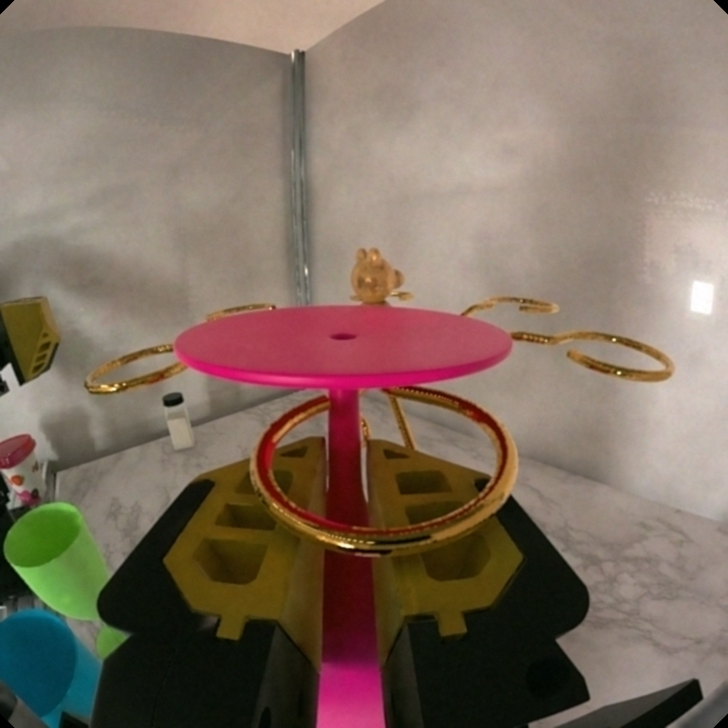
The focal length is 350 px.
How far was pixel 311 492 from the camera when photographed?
2.48 inches

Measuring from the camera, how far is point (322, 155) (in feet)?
2.417

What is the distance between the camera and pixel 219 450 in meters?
0.609

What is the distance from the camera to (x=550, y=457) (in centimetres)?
51.4

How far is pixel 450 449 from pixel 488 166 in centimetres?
48.8

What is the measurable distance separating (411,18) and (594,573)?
38.14 inches

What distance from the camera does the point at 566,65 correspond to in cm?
31.3

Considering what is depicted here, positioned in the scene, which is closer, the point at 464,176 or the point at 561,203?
the point at 561,203

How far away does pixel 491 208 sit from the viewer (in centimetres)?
49.0

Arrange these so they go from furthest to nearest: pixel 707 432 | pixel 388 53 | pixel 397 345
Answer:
pixel 388 53
pixel 707 432
pixel 397 345

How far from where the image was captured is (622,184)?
1.086 feet

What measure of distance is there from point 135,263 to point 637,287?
0.892 meters

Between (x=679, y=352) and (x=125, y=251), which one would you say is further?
(x=125, y=251)

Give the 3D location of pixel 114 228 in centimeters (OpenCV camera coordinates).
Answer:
(-51.5, -27.9, 55.0)

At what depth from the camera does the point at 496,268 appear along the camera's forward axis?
0.515 m

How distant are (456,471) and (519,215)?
1.673ft

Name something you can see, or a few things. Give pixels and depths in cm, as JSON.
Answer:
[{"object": "white cup", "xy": [32, 478], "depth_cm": 38.8}, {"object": "pink wine glass", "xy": [333, 343], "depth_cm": 7.2}, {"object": "gold wine glass rack", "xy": [370, 541], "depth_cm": 4.2}, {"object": "white bottle", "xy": [179, 440], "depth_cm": 59.9}]

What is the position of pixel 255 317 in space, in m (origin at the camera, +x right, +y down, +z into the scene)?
(-0.031, -0.013, 0.095)
